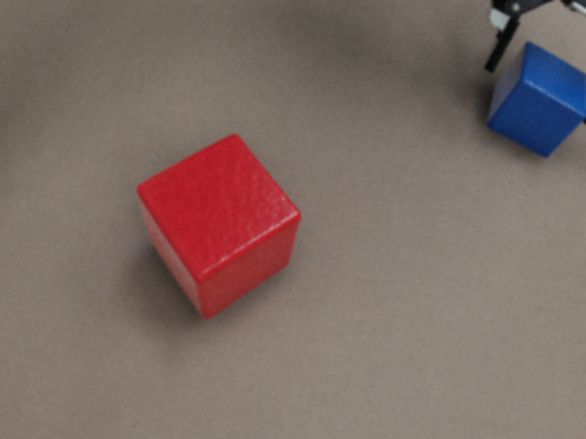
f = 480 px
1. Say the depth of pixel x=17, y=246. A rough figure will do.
21 centimeters.
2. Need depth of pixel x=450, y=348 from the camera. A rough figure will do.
21 centimeters.
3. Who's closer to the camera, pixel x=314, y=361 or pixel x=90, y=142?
Pixel x=314, y=361.
